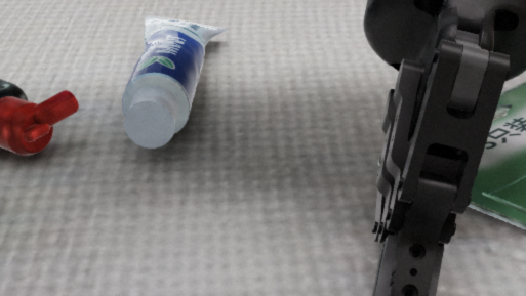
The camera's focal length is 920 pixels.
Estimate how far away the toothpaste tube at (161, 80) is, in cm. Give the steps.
Physical size: about 3.6 cm
Edges: (131, 72), (195, 91)
Apparent size = sqrt((195 - 131)^2 + (91 - 72)^2) = 67 px
Depth = focal length * physical size / apparent size = 920 * 3.6 / 67 = 49.4 cm
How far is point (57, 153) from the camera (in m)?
0.50
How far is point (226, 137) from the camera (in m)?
0.51
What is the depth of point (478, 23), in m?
0.34
